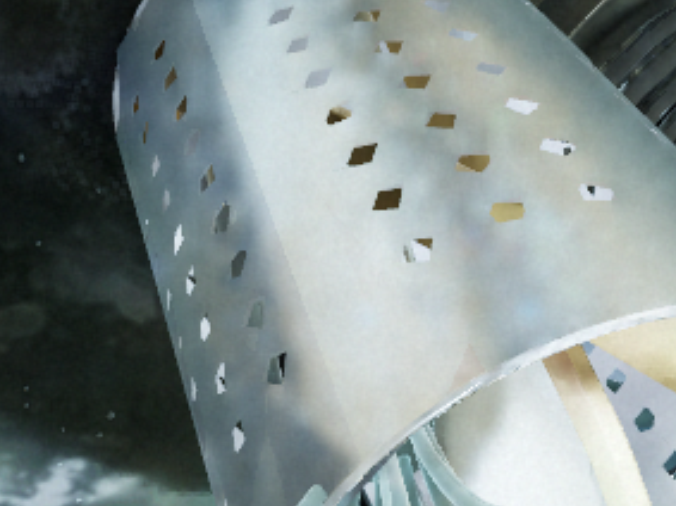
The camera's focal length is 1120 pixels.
What is the true 3D distance from the point at 65,199 to the steel utensil holder @ 586,278? Tell me briefly. I'd say 20.0 cm.
Could you check which is nearer to the camera, the point at 531,60 or the steel utensil holder @ 586,278? Tell me briefly. The steel utensil holder @ 586,278.
Depth to the point at 636,199, please. Tell me briefly. Roughly 18.2 cm.
Depth ordering question: the point at 103,268 in front of the point at 514,44 relative to the camera? No.
